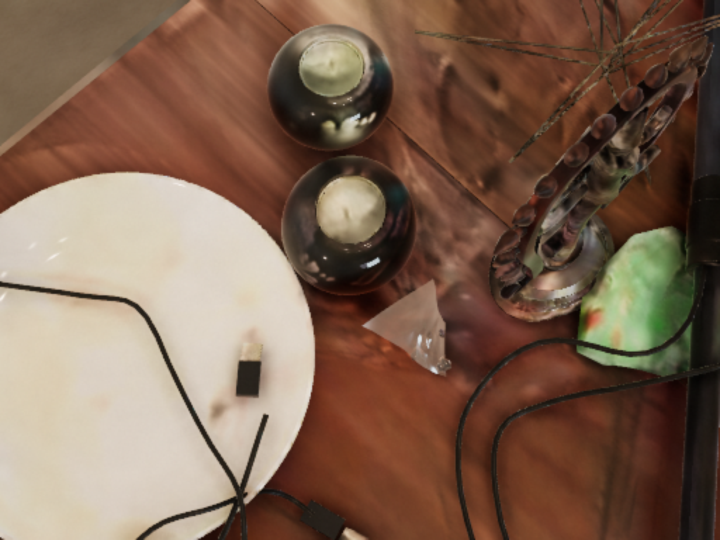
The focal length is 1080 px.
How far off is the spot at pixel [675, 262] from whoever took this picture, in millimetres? 651 mm
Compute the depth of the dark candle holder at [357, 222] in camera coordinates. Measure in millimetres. 603 mm
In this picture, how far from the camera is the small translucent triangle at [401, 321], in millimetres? 592 mm
